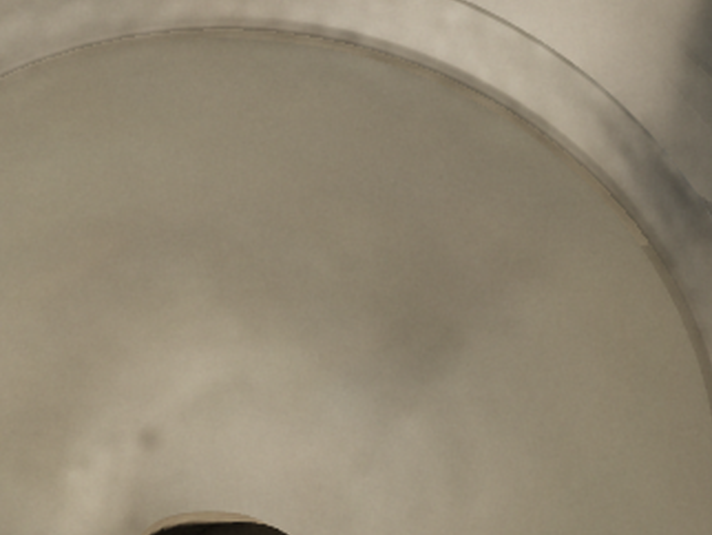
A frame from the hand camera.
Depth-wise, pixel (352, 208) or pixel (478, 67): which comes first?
pixel (478, 67)

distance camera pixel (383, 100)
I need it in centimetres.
8.5

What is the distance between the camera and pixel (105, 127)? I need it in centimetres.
8.8

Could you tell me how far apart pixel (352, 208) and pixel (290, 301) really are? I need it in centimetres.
2.5

